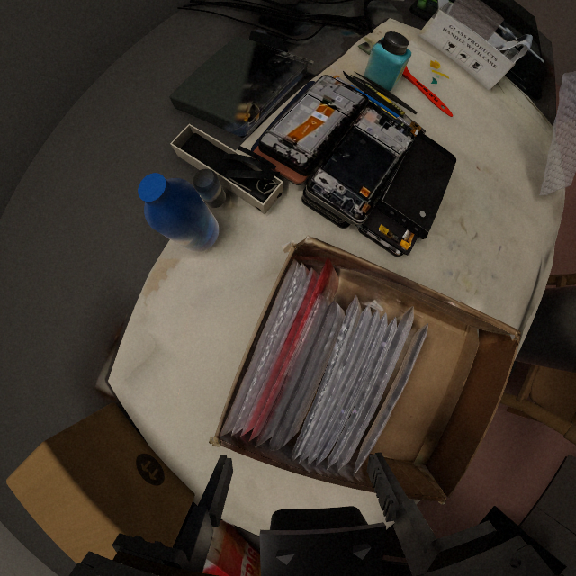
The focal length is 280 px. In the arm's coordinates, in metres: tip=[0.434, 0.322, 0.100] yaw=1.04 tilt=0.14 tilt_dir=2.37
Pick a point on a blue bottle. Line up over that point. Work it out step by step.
Blue bottle: at (196, 230)
Where the gripper would land: (292, 404)
Error right in the picture ≈ -0.090 m
Error up in the picture ≈ 0.161 m
Picture right, in the arm's axes = (cos(yaw), sin(yaw)) = (cos(1.04), sin(1.04)) = (0.506, 0.862)
Picture up, in the arm's axes = (-sin(yaw), cos(yaw)) = (-0.862, 0.506)
Move = error right × picture right + error up × picture up = -0.090 × (0.506, 0.862) + 0.161 × (-0.862, 0.506) = (-0.184, 0.004) m
Target = tip + move = (0.434, 0.322) + (-0.184, 0.004) = (0.250, 0.326) m
Length of the move = √((-0.184)² + 0.004²) = 0.184 m
Lined up to begin with (within 0.02 m)? 0.184 ≥ 0.02, so no
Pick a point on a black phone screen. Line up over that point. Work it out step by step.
Black phone screen: at (401, 204)
Where the gripper would land: (292, 404)
Error right in the picture ≈ 0.134 m
Error up in the picture ≈ 0.210 m
Picture right, in the arm's axes = (cos(yaw), sin(yaw)) = (cos(1.04), sin(1.04)) = (0.506, 0.862)
Picture up, in the arm's axes = (-sin(yaw), cos(yaw)) = (-0.862, 0.506)
Move = error right × picture right + error up × picture up = 0.134 × (0.506, 0.862) + 0.210 × (-0.862, 0.506) = (-0.113, 0.222) m
Target = tip + move = (0.434, 0.322) + (-0.113, 0.222) = (0.321, 0.544) m
Length of the move = √((-0.113)² + 0.222²) = 0.249 m
Lined up to begin with (within 0.02 m)? 0.249 ≥ 0.02, so no
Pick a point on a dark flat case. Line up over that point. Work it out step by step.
Dark flat case: at (245, 85)
Where the gripper would land: (292, 404)
Error right in the picture ≈ -0.060 m
Error up in the picture ≈ 0.385 m
Picture right, in the arm's axes = (cos(yaw), sin(yaw)) = (cos(1.04), sin(1.04)) = (0.506, 0.862)
Picture up, in the arm's axes = (-sin(yaw), cos(yaw)) = (-0.862, 0.506)
Move = error right × picture right + error up × picture up = -0.060 × (0.506, 0.862) + 0.385 × (-0.862, 0.506) = (-0.362, 0.143) m
Target = tip + move = (0.434, 0.322) + (-0.362, 0.143) = (0.072, 0.465) m
Length of the move = √((-0.362)² + 0.143²) = 0.389 m
Lined up to begin with (within 0.02 m)? 0.389 ≥ 0.02, so no
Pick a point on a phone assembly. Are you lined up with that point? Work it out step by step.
Phone assembly: at (359, 154)
Where the gripper would land: (292, 404)
Error right in the picture ≈ 0.082 m
Error up in the picture ≈ 0.266 m
Picture right, in the arm's axes = (cos(yaw), sin(yaw)) = (cos(1.04), sin(1.04)) = (0.506, 0.862)
Picture up, in the arm's axes = (-sin(yaw), cos(yaw)) = (-0.862, 0.506)
Move = error right × picture right + error up × picture up = 0.082 × (0.506, 0.862) + 0.266 × (-0.862, 0.506) = (-0.188, 0.205) m
Target = tip + move = (0.434, 0.322) + (-0.188, 0.205) = (0.246, 0.527) m
Length of the move = √((-0.188)² + 0.205²) = 0.278 m
Lined up (within 0.02 m)? 0.278 ≥ 0.02, so no
